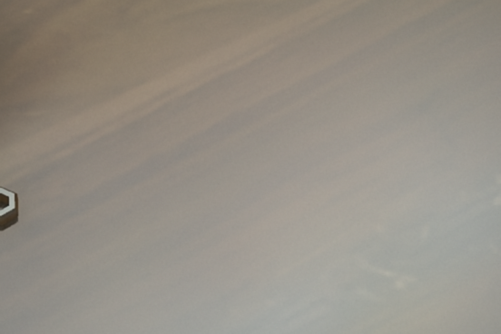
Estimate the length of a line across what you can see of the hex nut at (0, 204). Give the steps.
Real size ≈ 1.0 cm
Edges: (0, 186), (0, 224)
Apparent size = 224 − 186 = 38 px
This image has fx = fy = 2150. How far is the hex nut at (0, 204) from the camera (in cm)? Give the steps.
Distance = focal length × real size ÷ apparent size = 2150 × 1.0 ÷ 38 = 56.6 cm
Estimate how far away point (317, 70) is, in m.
0.580
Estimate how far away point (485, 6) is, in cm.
59.0
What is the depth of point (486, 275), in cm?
54.7
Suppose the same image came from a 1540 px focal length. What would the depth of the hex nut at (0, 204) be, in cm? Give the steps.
Distance = focal length × real size ÷ apparent size = 1540 × 1.0 ÷ 38 = 40.5 cm
